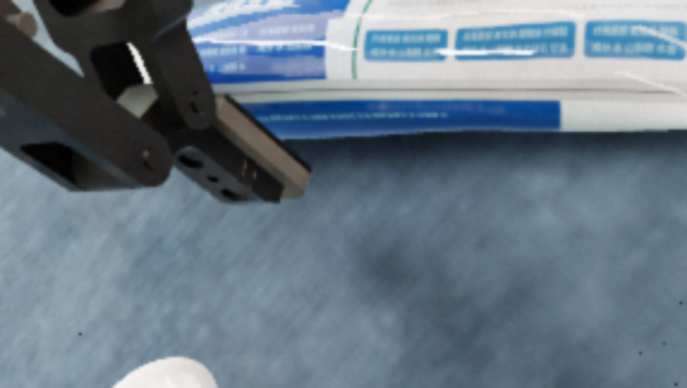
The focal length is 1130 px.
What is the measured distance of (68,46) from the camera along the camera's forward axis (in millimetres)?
251

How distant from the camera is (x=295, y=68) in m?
0.293

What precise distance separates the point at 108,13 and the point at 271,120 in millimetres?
76

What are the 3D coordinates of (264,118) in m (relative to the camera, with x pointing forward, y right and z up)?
(0.306, -0.021, 0.020)

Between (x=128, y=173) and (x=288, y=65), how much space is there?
3.00 inches

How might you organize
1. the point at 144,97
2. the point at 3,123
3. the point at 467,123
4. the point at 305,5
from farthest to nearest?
the point at 305,5, the point at 467,123, the point at 144,97, the point at 3,123

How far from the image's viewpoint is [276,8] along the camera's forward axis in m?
0.302

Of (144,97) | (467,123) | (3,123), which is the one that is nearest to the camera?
(3,123)

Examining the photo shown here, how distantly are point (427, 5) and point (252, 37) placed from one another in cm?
5.0

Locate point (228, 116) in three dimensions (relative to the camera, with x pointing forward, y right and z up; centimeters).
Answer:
(25.7, -2.6, 1.8)

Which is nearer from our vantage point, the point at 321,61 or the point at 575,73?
the point at 575,73

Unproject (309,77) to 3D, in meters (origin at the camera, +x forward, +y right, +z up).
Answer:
(0.292, -0.009, 0.030)

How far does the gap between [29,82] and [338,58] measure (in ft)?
0.311

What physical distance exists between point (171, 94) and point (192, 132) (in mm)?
14

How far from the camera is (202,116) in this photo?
0.248 meters

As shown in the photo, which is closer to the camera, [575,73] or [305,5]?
[575,73]

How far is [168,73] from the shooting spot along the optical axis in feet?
0.790

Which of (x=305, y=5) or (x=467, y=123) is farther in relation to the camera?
(x=305, y=5)

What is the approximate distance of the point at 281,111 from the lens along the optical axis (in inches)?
11.87

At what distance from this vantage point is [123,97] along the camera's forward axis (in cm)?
25.4

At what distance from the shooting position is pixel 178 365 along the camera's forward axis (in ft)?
0.885

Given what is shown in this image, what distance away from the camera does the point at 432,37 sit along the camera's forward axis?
27.6 centimetres

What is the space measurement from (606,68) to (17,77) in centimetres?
12.7
